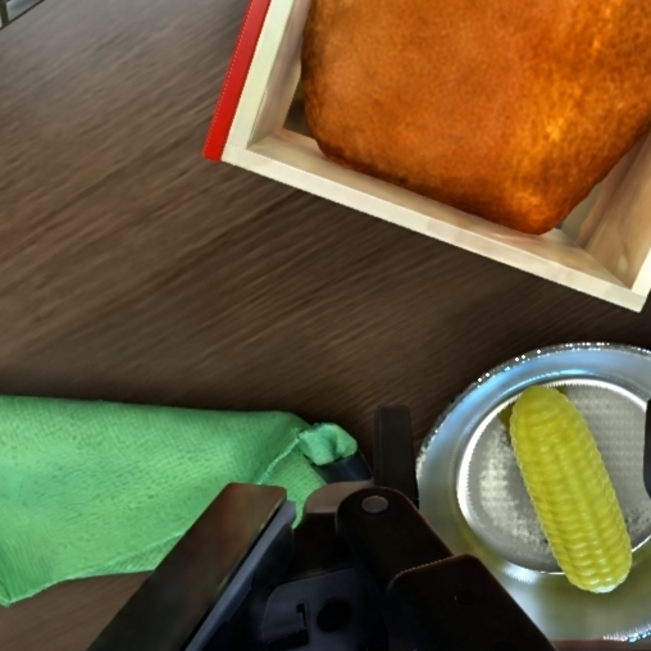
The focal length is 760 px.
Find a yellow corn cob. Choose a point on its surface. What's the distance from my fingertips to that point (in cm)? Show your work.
Where the fingertips would meet: pixel (524, 435), depth ≈ 16.6 cm
Yellow corn cob: pixel (574, 510), depth ≈ 29.2 cm
Forward = object depth - fingertip depth = 29.2 - 16.6 = 12.6 cm
Right of the fingertips ≈ 4.4 cm
Down from the fingertips ≈ 5.6 cm
Total distance = √(forward² + right² + down²) = √(12.6² + 4.4² + 5.6²) = 14.5 cm
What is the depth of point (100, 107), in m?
0.288
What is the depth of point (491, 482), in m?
0.325
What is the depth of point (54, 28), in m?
0.281
